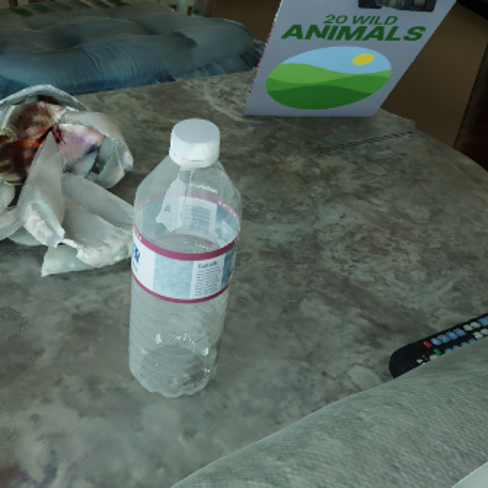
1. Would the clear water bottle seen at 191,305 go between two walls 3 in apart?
Yes.
